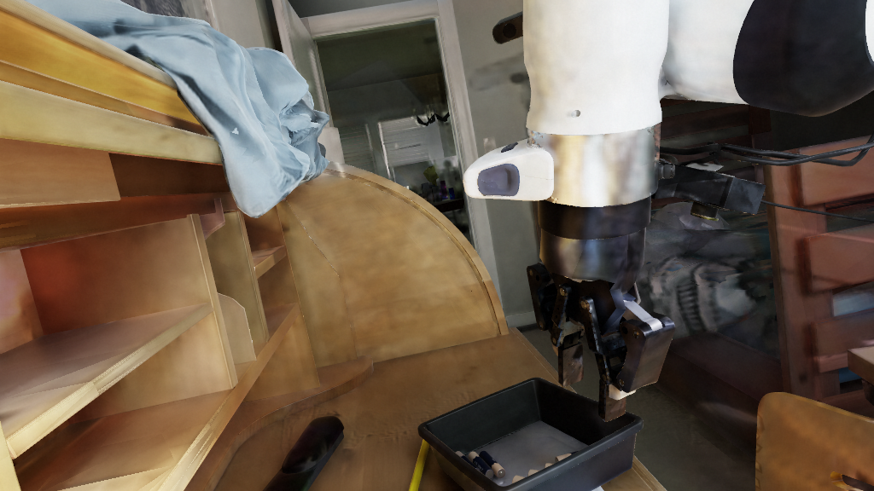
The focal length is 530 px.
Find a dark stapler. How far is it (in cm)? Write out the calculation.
Pixel: (315, 459)
Edges: (292, 448), (322, 469)
Size in pixels = √((322 - 292)² + (469 - 448)²) = 37 px
Real size ≈ 4.6 cm
Depth = focal length · real size / size in pixels = 530 · 4.6 / 37 = 65.9 cm
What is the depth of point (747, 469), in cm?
167.7
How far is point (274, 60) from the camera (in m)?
0.501
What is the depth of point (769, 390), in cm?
143.5
